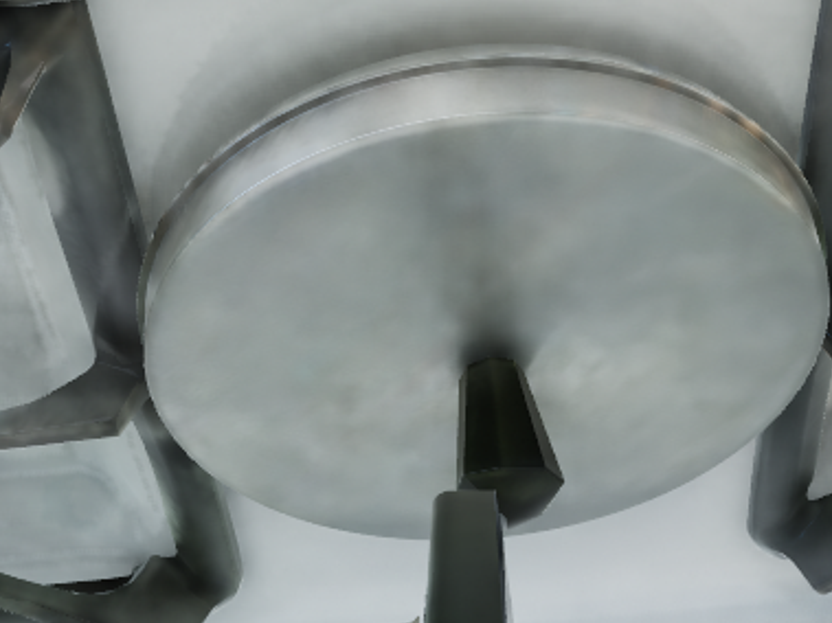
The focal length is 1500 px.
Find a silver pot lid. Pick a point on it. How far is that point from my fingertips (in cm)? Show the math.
Where the fingertips would meet: at (721, 560), depth ~ 16.8 cm
Silver pot lid: at (350, 312), depth ~ 31.9 cm
Ahead = object depth - fingertip depth = 31.9 - 16.8 = 15.1 cm
Right of the fingertips ~ -5.1 cm
Down from the fingertips ~ -1.4 cm
Distance = sqrt(ahead**2 + right**2 + down**2) = sqrt(15.1**2 + (-5.1)**2 + (-1.4)**2) = 16.0 cm
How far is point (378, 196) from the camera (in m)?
0.295
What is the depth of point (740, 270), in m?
0.321
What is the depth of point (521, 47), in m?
0.298
